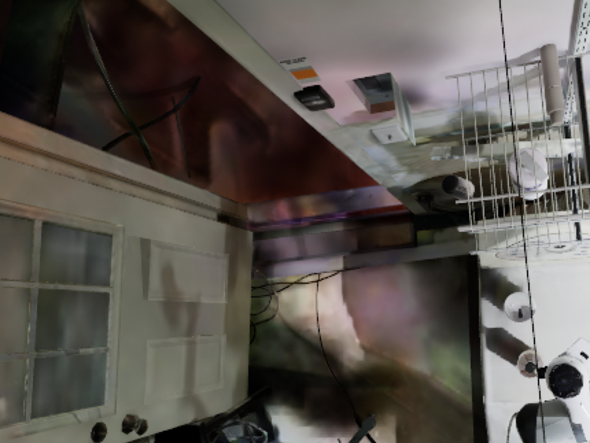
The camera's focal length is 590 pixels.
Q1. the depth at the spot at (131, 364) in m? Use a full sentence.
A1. The estimated depth of the spot at (131, 364) from the camera is 2.0 m.

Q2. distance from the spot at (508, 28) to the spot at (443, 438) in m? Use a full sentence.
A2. The distance from the spot at (508, 28) to the spot at (443, 438) is 2.0 m.

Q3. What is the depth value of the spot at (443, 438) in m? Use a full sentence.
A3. The camera sees the spot at (443, 438) at a depth of 2.5 m.

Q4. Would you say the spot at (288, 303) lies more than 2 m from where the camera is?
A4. yes

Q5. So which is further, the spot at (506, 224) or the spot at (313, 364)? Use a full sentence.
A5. From the camera's viewpoint, the farther of the spot at (506, 224) and the spot at (313, 364) is the spot at (313, 364).

